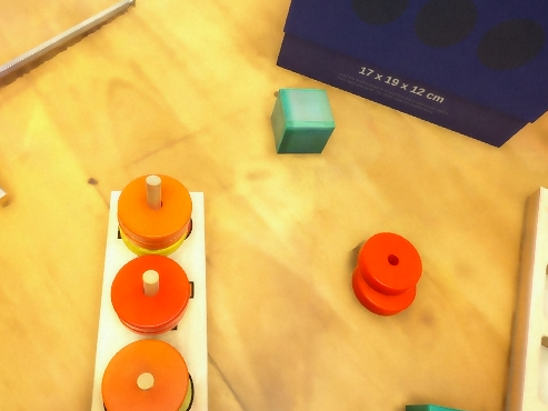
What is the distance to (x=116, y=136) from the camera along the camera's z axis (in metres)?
0.253

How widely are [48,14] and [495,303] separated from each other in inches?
14.87

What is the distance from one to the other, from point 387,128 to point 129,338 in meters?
0.237

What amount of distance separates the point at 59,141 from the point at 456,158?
284 millimetres

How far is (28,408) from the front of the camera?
17.0 centimetres

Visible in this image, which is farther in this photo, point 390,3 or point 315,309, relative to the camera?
point 390,3

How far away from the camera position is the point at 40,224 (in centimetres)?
21.3

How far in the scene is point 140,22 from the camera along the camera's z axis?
1.009 feet

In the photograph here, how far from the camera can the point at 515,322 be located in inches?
9.76

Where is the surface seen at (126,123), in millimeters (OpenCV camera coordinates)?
(-101, -55, 259)

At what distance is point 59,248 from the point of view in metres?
0.209

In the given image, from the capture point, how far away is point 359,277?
0.754 feet

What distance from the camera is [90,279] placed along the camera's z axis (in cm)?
20.5

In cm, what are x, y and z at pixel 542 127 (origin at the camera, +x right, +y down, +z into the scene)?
(22.6, -6.5, 34.7)

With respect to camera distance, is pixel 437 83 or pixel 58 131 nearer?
pixel 58 131

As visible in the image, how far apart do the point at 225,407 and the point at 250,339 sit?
0.119ft

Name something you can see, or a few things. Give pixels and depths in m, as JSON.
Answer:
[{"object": "blue box", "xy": [335, 63], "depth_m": 0.300}, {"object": "red disc", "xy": [402, 267], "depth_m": 0.227}]

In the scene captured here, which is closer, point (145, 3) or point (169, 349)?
point (169, 349)
